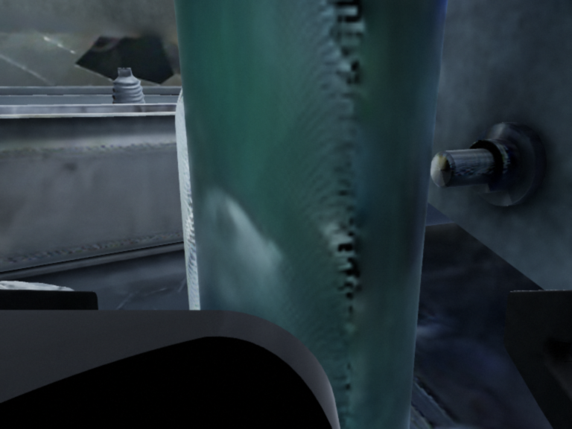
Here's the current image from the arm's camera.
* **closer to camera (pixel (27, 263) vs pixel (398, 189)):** pixel (398, 189)
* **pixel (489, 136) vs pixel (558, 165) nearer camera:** pixel (558, 165)
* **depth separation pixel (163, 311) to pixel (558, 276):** 15 cm
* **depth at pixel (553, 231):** 17 cm
